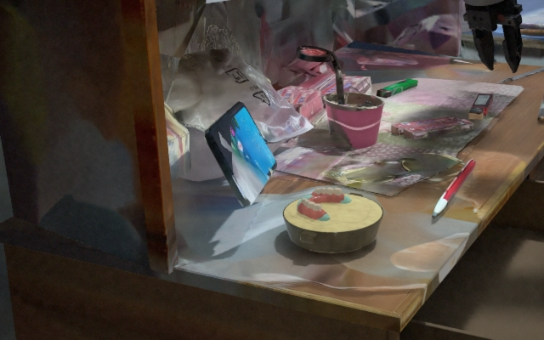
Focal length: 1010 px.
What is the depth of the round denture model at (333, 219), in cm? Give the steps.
True size ≈ 8.6 cm
Opposite edges: (283, 216), (380, 223)
Size in the image = sqrt((380 - 283)^2 + (223 - 216)^2) = 97 px
Depth = focal length * true size / size in the image = 1010 * 8.6 / 97 = 89.5 cm
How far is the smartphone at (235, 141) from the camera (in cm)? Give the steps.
True size ≈ 7.8 cm
Opposite edges: (221, 115), (262, 189)
Size in the image = sqrt((262 - 221)^2 + (189 - 115)^2) = 85 px
Depth = focal length * true size / size in the image = 1010 * 7.8 / 85 = 92.7 cm
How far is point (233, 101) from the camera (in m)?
1.064
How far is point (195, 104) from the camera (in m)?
1.054
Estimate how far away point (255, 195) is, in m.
0.911
